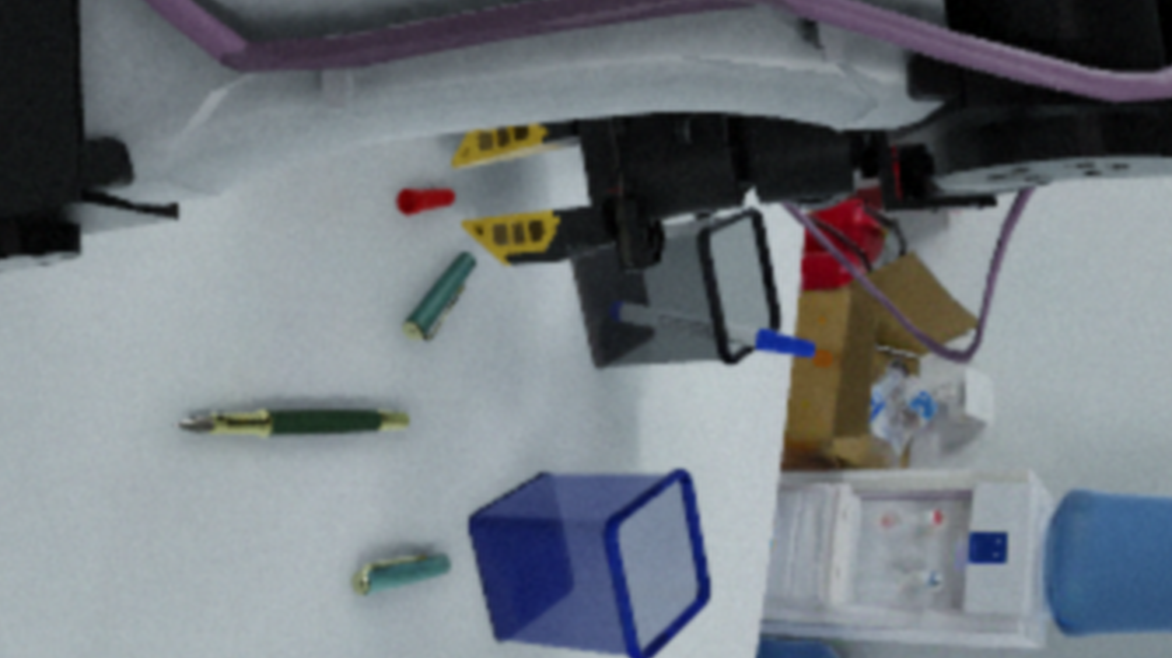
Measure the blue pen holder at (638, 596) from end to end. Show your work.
Actual size ≈ 12.7 cm
Edge pixels: (479, 571), (706, 565)
Size in the image = √((706 - 479)² + (571 - 565)²) = 227 px
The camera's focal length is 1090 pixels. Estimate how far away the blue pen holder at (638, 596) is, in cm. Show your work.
Depth = focal length · actual size / size in the image = 1090 · 12.7 / 227 = 61.0 cm
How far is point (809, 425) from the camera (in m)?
2.278
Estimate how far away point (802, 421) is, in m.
2.292
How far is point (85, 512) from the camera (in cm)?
39.8
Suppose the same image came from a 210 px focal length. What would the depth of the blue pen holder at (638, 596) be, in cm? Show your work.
Depth = focal length · actual size / size in the image = 210 · 12.7 / 227 = 11.7 cm
